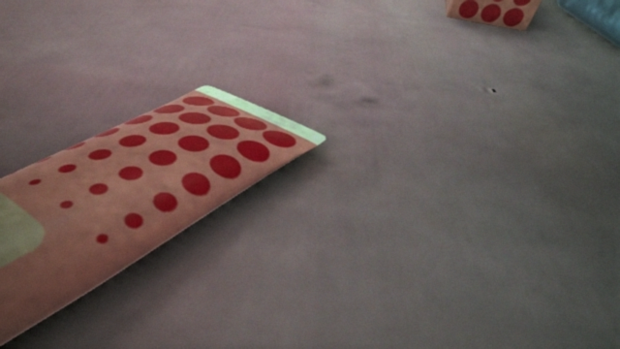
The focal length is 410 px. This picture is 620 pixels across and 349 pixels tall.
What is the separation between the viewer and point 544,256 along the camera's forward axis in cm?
11.0

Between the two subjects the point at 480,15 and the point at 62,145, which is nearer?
the point at 62,145

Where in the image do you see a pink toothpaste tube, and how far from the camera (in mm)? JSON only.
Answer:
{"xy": [173, 175], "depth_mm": 96}

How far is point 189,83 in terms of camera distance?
0.499 feet

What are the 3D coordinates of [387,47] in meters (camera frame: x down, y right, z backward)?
(-0.060, 0.036, -0.194)

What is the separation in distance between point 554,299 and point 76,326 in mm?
108

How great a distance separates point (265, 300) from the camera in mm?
91

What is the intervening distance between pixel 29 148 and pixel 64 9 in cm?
10.1

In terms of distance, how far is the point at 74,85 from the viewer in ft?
0.469

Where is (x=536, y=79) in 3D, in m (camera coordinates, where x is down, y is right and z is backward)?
(-0.043, 0.103, -0.187)

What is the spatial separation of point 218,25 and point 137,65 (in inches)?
1.95

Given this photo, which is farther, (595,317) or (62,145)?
(62,145)

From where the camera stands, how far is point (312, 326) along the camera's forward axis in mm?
88

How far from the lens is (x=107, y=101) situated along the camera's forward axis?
0.454 ft

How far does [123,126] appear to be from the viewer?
112 mm

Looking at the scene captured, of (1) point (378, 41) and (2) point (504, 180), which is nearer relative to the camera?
(2) point (504, 180)

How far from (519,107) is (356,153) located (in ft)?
0.265

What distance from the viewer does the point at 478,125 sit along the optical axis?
153 millimetres
